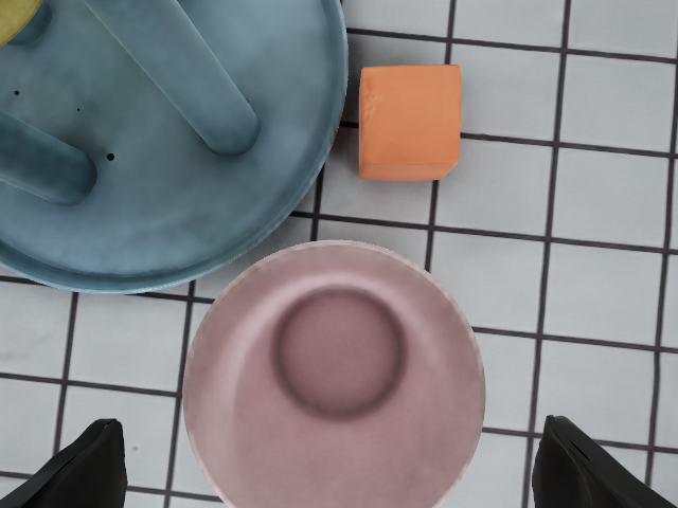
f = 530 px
From the image, the width of the orange block is estimated at 35 millimetres.
